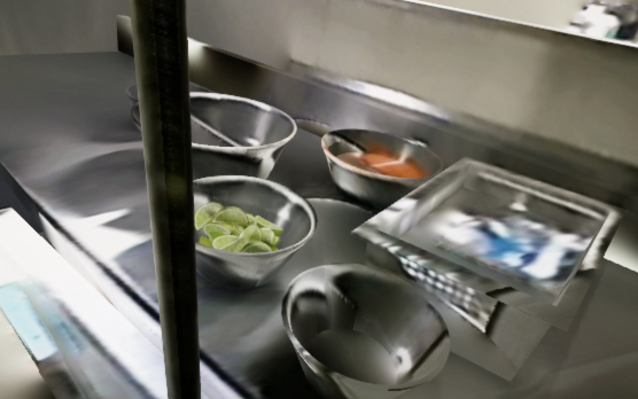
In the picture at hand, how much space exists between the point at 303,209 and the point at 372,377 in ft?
0.802

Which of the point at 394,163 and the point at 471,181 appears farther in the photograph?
the point at 394,163

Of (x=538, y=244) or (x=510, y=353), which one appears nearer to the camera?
(x=510, y=353)

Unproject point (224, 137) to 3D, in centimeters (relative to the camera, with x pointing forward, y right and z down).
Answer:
(88.9, -19.9, -13.1)

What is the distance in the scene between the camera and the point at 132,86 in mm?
969

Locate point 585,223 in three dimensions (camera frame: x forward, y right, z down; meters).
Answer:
(0.704, 0.428, 0.038)

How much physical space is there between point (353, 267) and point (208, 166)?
0.985 ft

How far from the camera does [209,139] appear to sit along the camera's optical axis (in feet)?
2.899

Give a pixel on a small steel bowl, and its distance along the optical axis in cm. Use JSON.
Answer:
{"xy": [358, 313], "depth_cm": 51.5}

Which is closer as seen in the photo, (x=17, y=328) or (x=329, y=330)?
(x=17, y=328)

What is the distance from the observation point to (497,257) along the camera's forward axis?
0.588 m

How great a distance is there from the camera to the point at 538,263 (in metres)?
0.595

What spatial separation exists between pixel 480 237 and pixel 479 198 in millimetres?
141

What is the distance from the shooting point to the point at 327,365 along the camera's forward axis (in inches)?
18.24

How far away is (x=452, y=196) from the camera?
2.421 feet

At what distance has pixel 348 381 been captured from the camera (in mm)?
363

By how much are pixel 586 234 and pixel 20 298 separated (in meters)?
0.793

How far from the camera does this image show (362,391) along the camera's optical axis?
0.375 metres
